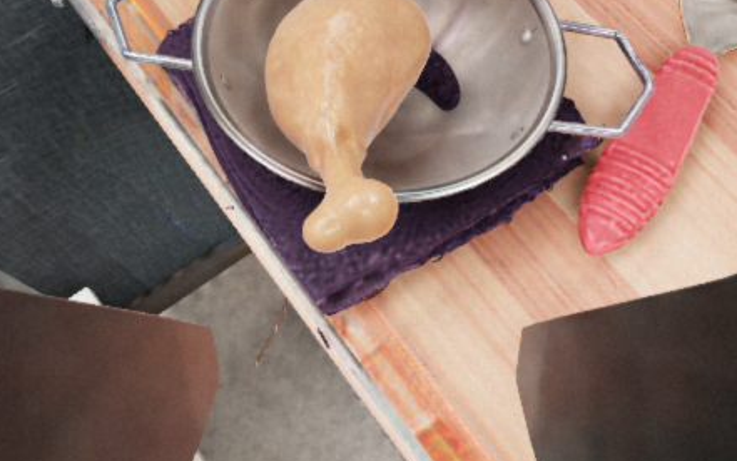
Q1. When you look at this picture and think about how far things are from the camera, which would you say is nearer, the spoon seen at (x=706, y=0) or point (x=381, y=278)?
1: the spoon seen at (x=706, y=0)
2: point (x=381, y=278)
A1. 2

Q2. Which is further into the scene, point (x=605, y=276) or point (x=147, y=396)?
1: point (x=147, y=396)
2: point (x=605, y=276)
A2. 2

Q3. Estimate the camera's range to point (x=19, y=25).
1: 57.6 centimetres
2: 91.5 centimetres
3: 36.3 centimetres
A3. 3

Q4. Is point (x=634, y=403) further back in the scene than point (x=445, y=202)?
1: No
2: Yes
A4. 1

